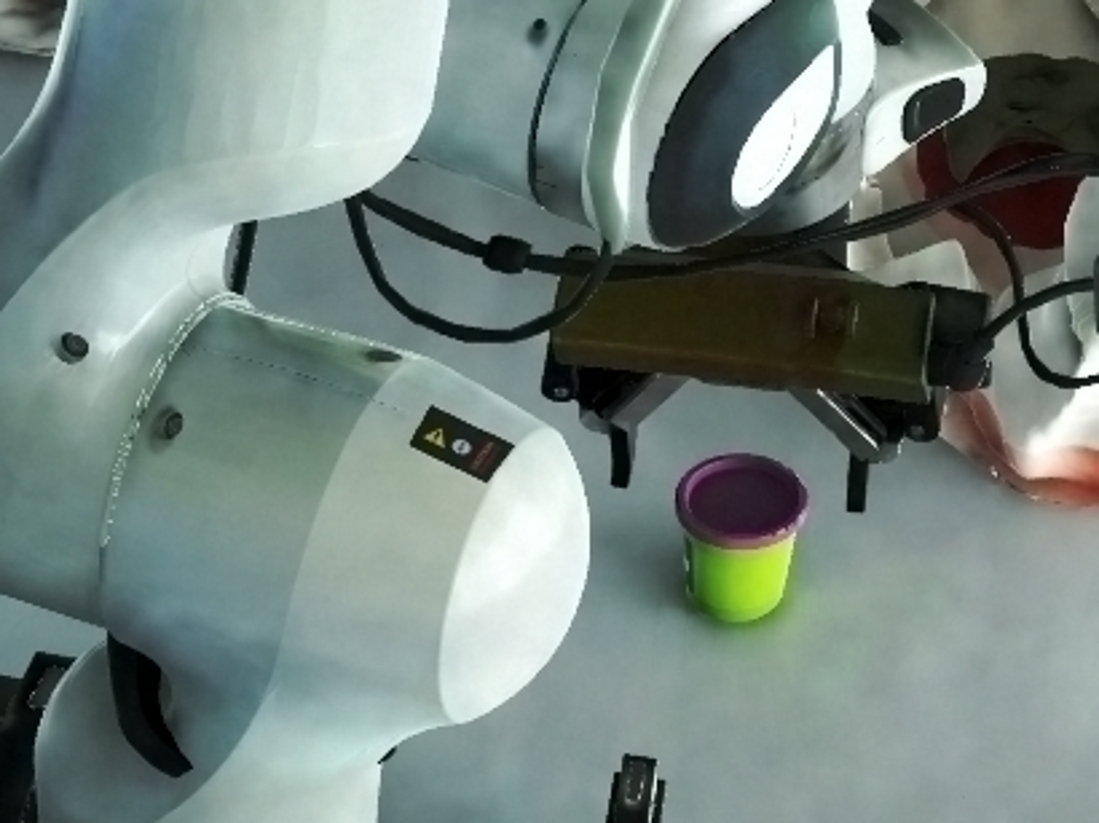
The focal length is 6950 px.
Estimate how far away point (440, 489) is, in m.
2.057
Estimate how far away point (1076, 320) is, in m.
2.688
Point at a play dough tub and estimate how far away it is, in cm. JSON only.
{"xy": [765, 572], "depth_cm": 268.6}
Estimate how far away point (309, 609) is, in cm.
206.4
